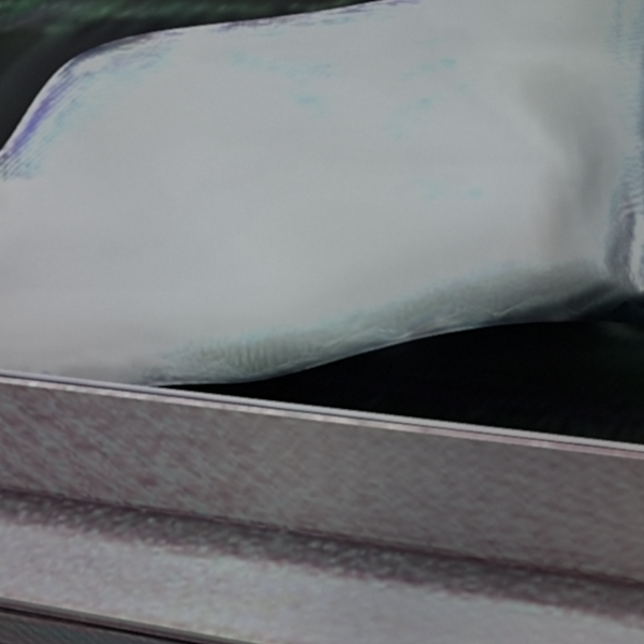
Query: The spot at pixel [494, 313] vs the metal conveyor rail located at [640, 637]: is the first one farther from the camera? Yes or no?
Result: yes
Query: Give me the depth of the spot at pixel [0, 217]. Use a full sentence.
Result: The spot at pixel [0, 217] appears at a camera distance of 53.4 cm.
Query: Distance from camera to the spot at pixel [356, 87]: does it exceed 30 cm? Yes or no?
Result: yes
Query: In this picture, how far from the camera is the spot at pixel [88, 275]? Use a full sentence.
Result: The scene depth at the spot at pixel [88, 275] is 50.7 cm.
